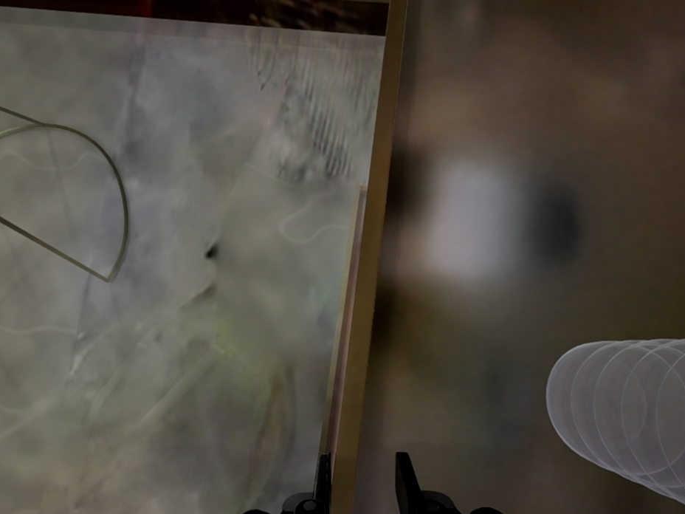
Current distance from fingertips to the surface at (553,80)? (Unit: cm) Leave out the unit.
26.4
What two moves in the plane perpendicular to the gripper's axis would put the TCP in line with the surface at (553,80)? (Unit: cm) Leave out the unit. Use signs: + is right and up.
12.7, 22.3
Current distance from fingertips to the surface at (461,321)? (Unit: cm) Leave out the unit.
9.5
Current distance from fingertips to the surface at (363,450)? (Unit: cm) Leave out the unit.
1.1
